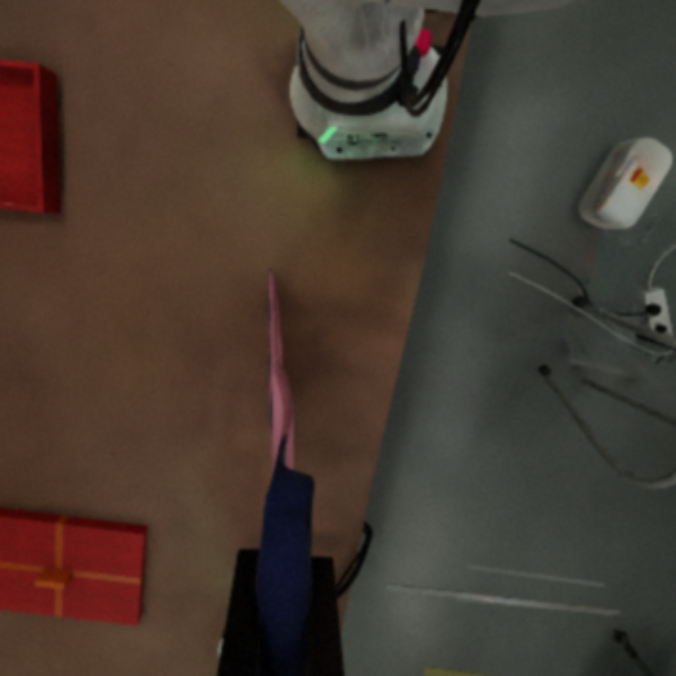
Question: what depth is the lid at (67, 574) at
In centimetres, please. Leave out the unit.
Answer: 68.8

Question: How far back from the pink garment at (290, 493) is the white container at (650, 163) along the optical axis in centimetres? Leave out the unit.
Answer: 113.6

Question: what is distance between the pink garment at (290, 493) and the white container at (650, 163)
In centimetres, please. Leave out the unit.
Answer: 164.8

Question: which one is more distant point (421, 250) or point (444, 487)
Answer: point (444, 487)

Question: How much distance separates the camera from point (667, 224) in centimetres? Leave out the unit.
Answer: 139.8

Question: Figure out the depth difference between point (266, 451) and the closer point (190, 105)
In centimetres, please. Leave out the unit.
Answer: 20.8

